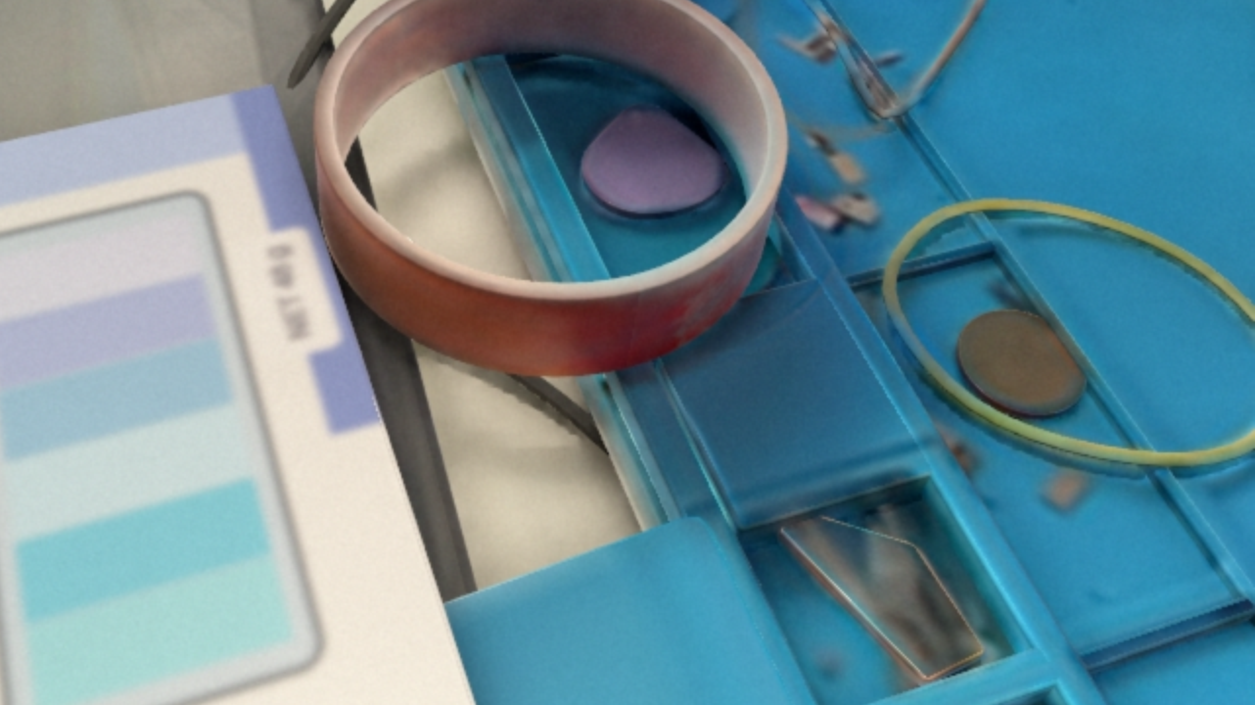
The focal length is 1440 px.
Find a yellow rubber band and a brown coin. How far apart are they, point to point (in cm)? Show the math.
Yellow rubber band: pixel (942, 378), depth ≈ 25.2 cm
Brown coin: pixel (1038, 365), depth ≈ 25.8 cm
Offset in the image plane ≈ 1.9 cm
Depth offset = 25.8 - 25.2 = 0.6 cm
Total distance = √(offset in the image plane² + depth offset²) = √(1.9² + 0.6²) = 2.0 cm
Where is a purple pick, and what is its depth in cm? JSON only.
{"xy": [613, 169], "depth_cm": 28.4}
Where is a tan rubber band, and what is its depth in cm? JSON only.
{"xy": [946, 51], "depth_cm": 31.3}
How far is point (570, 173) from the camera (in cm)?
28.6
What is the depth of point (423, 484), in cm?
24.0
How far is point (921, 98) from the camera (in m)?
0.31
